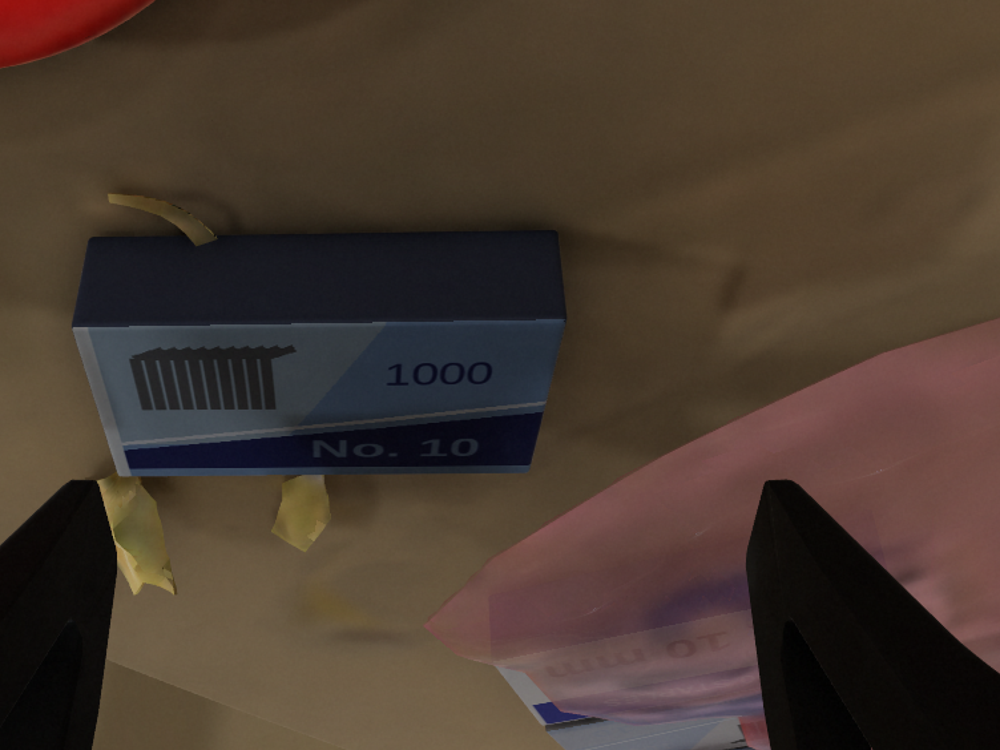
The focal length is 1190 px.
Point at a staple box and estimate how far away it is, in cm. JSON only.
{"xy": [422, 391], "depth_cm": 13.8}
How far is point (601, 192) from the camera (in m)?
0.13
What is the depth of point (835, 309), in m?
0.15
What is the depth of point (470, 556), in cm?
20.6
